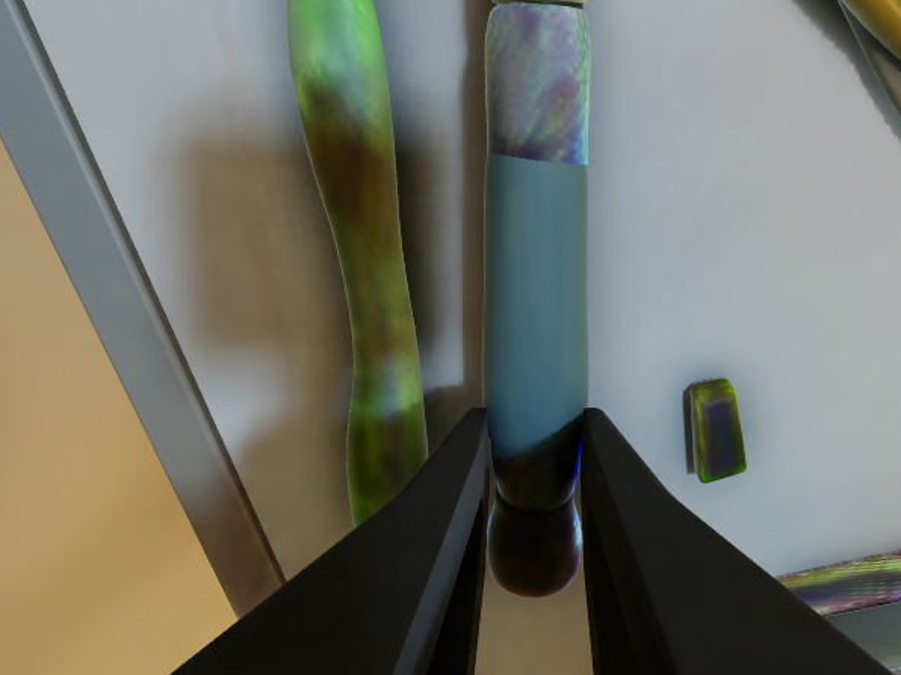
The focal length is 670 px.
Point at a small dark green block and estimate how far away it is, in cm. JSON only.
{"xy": [717, 396], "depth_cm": 12.8}
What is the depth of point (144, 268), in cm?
12.4
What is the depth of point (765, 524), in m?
0.145
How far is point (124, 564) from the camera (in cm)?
104.3
